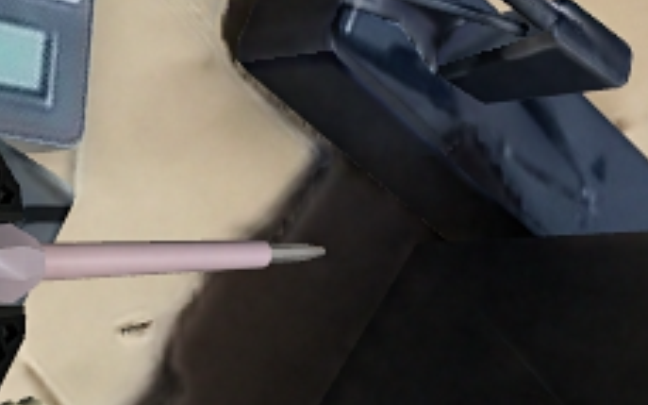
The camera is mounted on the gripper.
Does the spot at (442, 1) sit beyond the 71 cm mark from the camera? no
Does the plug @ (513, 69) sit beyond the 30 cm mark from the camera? yes
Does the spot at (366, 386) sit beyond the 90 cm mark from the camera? no
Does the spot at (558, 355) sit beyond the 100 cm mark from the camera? no
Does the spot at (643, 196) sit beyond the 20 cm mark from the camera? yes
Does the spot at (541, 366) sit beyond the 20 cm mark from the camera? yes
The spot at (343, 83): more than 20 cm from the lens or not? yes
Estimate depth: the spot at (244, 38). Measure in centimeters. 43.3 cm
